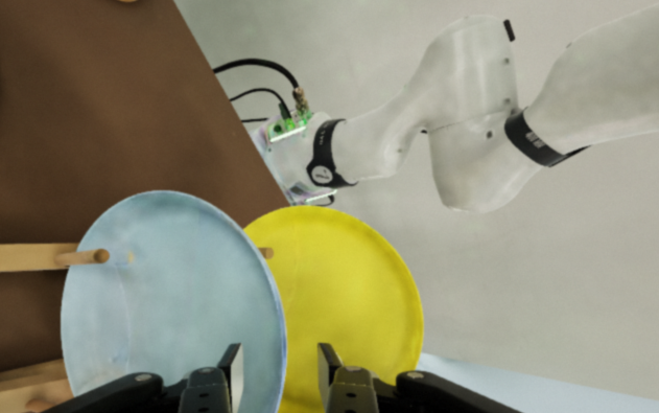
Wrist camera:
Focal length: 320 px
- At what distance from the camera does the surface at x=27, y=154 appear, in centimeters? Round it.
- Its depth is about 23 cm.
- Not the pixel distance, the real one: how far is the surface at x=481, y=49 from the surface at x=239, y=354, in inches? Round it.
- Estimated: 18 in.
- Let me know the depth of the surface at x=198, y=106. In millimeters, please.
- The depth is 380 mm.
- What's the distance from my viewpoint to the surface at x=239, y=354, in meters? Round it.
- The surface at x=239, y=354 sits about 0.13 m away.
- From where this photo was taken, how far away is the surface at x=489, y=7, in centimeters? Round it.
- Looks like 74 cm.
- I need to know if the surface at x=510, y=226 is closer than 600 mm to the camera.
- Nope.
